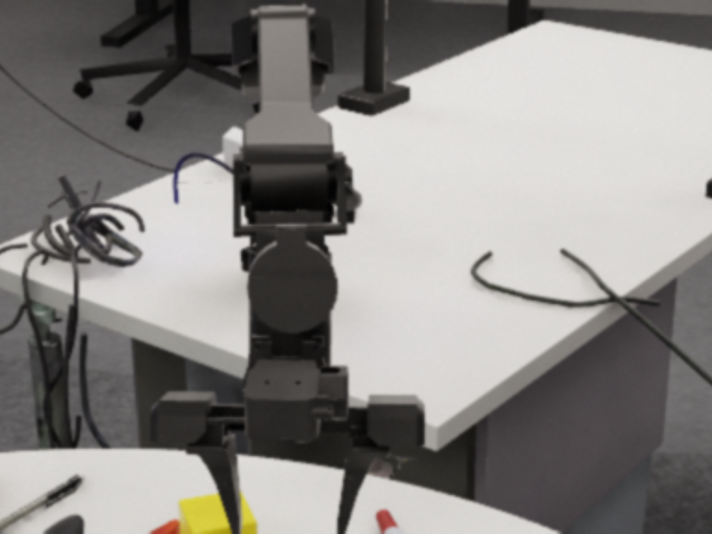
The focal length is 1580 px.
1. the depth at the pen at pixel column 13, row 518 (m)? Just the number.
1.26
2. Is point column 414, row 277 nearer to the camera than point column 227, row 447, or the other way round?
point column 227, row 447
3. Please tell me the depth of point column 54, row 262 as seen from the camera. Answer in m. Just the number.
1.67
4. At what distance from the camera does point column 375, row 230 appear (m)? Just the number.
1.75
